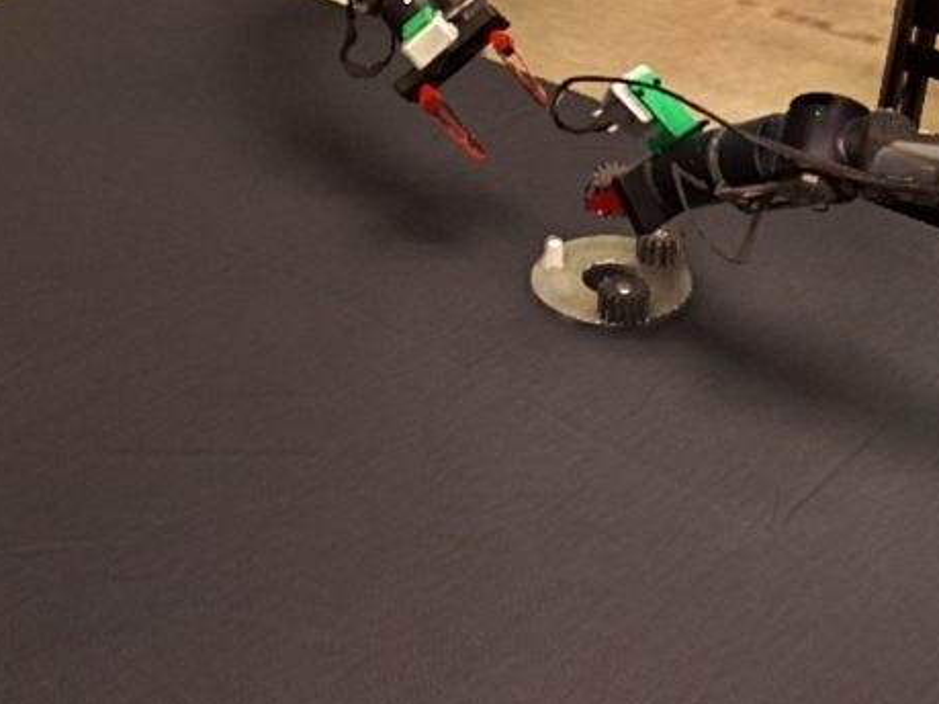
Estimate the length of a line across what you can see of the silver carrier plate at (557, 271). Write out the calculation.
True size: about 13.5 cm
Edges: (531, 283), (690, 283)
Size in the image = 690 - 531 = 159 px
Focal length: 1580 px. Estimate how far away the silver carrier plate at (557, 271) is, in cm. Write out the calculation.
Distance = focal length * true size / size in the image = 1580 * 13.5 / 159 = 134.2 cm
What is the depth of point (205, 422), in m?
1.184
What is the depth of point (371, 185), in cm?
149.8
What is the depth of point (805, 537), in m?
1.081
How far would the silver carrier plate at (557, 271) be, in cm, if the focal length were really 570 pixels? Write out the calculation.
Distance = focal length * true size / size in the image = 570 * 13.5 / 159 = 48.4 cm
